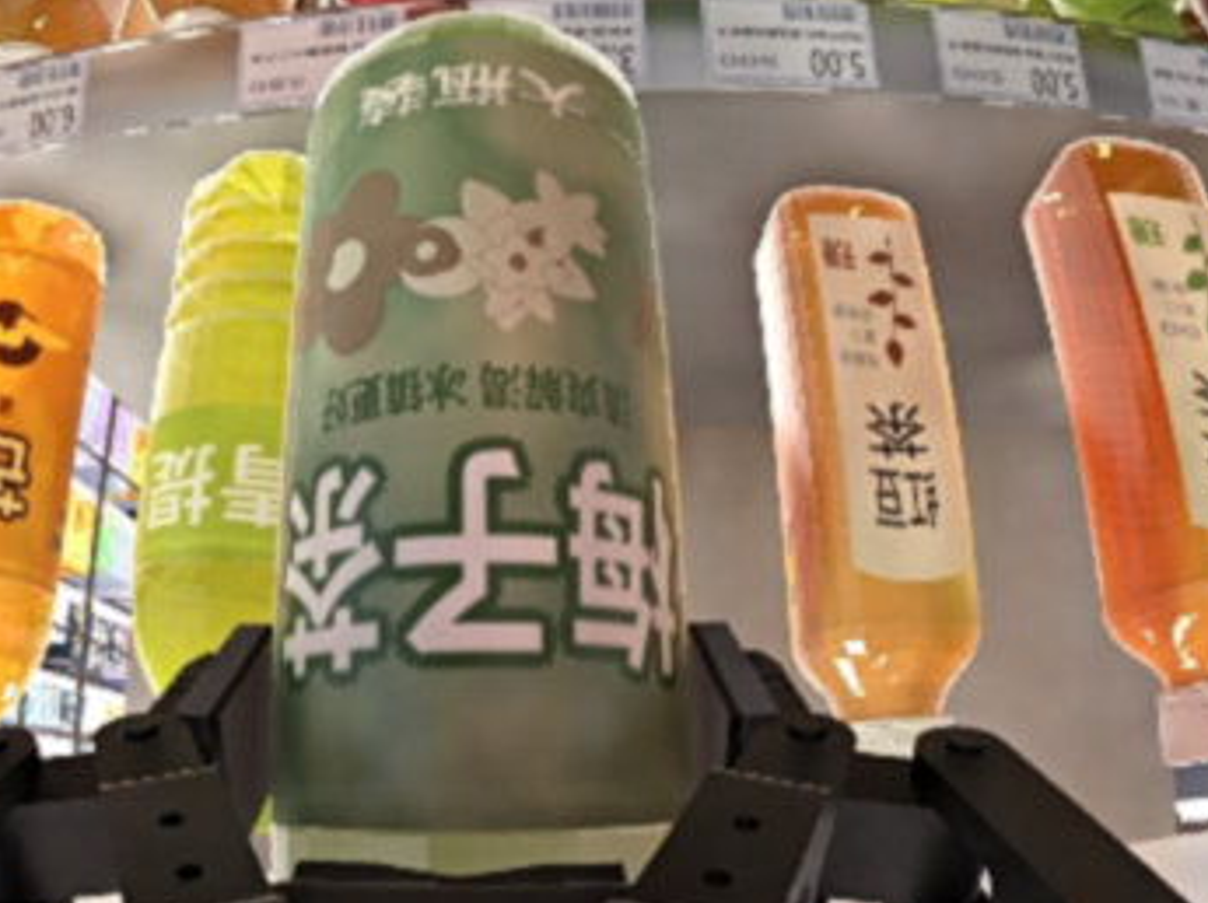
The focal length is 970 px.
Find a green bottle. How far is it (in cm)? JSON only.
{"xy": [551, 649], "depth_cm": 12.0}
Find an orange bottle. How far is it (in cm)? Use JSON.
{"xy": [1178, 544], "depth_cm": 21.3}
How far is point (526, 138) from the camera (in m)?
0.142
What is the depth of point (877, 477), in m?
0.261
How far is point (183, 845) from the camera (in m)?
0.078
